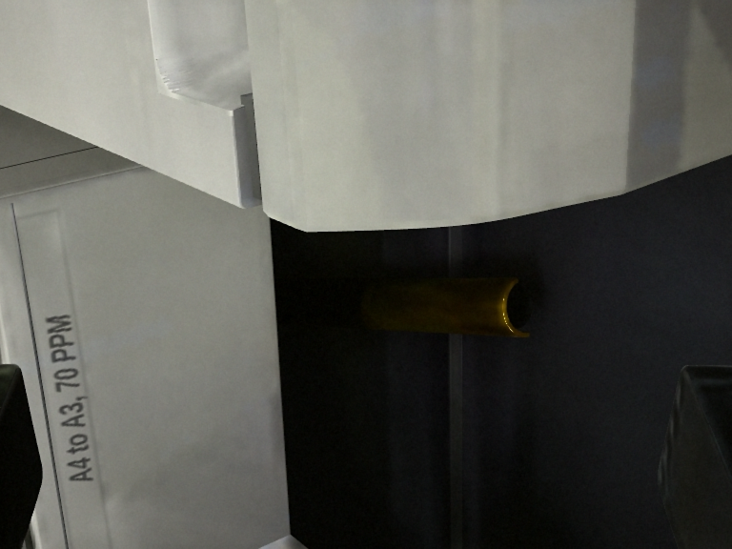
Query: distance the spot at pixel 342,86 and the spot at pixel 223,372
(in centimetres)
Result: 17.1
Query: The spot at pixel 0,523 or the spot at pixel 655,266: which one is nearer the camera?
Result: spot at pixel 0,523
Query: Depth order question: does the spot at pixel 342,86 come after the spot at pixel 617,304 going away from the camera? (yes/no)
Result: No
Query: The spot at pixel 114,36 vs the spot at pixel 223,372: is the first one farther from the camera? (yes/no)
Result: No
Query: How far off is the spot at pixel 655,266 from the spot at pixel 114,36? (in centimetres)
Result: 18.0
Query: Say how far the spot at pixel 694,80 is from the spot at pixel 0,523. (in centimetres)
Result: 14.2
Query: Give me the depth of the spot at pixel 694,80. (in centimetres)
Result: 20.3
